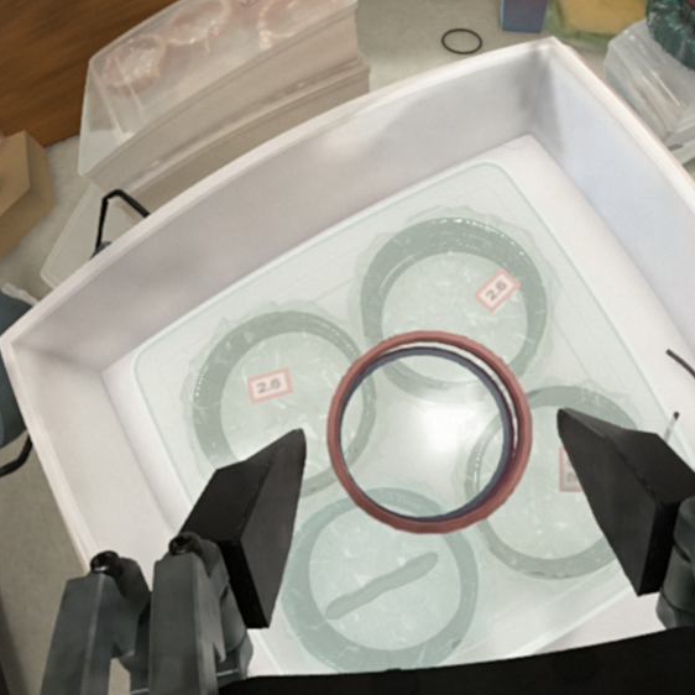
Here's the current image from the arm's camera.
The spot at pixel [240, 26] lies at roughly 14.1 inches from the camera.
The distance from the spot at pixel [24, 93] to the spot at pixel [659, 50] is 37.4 inches.
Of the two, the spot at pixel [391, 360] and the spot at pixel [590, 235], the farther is the spot at pixel [590, 235].
